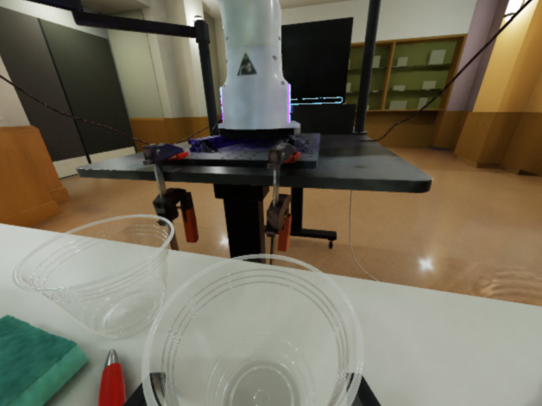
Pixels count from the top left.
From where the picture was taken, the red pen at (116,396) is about 13cm away.
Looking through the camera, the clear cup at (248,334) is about 15cm away.
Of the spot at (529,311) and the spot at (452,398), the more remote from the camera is the spot at (529,311).
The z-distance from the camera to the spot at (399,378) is 14cm.
